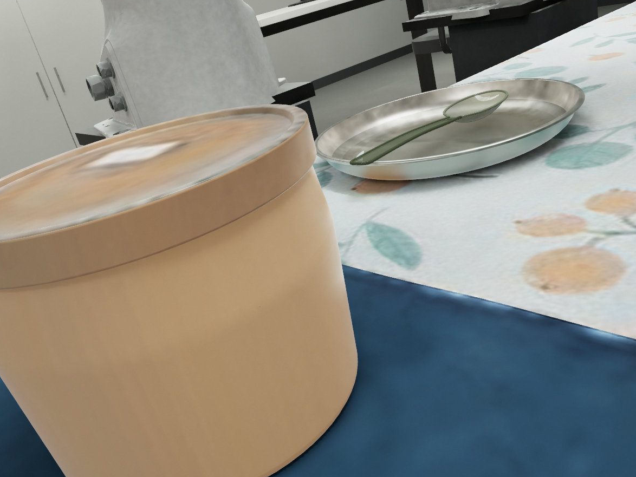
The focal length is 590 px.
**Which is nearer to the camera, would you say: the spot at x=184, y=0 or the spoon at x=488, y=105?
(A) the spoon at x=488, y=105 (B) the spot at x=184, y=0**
(A)

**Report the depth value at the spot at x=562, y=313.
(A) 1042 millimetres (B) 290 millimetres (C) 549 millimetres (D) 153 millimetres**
(D)

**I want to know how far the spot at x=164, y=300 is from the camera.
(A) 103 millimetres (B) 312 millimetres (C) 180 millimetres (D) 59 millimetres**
(A)

